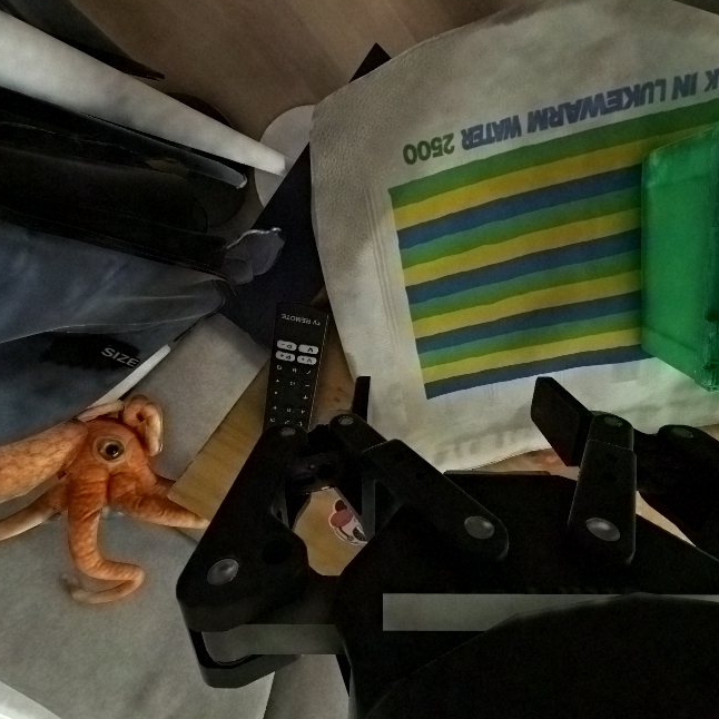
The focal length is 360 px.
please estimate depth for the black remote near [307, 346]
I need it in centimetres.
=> 26.2 centimetres
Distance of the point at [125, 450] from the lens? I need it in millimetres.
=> 829 millimetres
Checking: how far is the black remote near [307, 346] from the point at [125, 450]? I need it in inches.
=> 30.1 inches
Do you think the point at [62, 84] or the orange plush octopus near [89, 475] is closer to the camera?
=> the point at [62, 84]
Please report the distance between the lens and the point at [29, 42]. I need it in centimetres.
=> 22.7 centimetres
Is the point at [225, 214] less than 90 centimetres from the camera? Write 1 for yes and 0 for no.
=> 0
